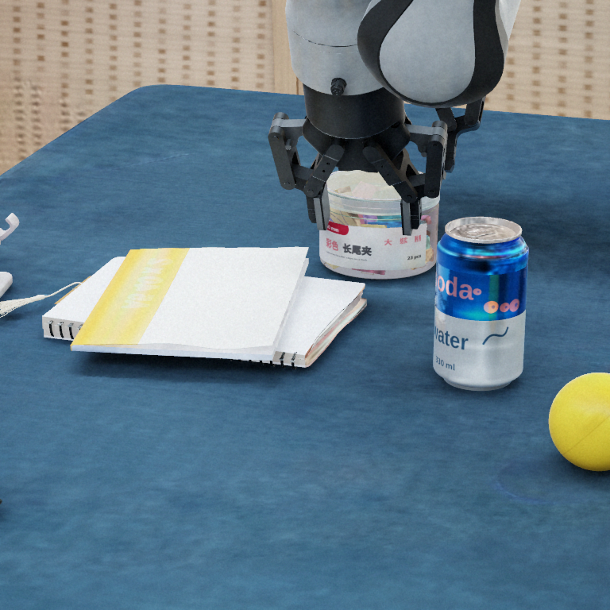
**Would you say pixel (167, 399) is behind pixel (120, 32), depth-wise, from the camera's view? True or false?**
false

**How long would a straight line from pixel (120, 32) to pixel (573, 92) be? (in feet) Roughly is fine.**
2 ft

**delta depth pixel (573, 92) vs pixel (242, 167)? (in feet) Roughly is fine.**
2 ft

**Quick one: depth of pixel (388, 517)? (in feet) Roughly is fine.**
4 ft

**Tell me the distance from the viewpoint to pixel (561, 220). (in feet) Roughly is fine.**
6 ft

